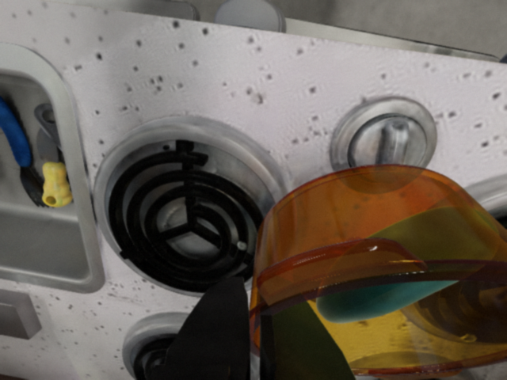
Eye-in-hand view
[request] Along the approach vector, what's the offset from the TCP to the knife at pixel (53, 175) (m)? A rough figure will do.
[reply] Estimated 0.15m.
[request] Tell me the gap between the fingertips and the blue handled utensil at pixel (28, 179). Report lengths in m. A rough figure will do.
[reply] approx 0.28m
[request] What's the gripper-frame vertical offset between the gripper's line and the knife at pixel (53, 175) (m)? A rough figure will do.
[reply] Move 0.03m up.
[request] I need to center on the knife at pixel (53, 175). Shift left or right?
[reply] That's left.
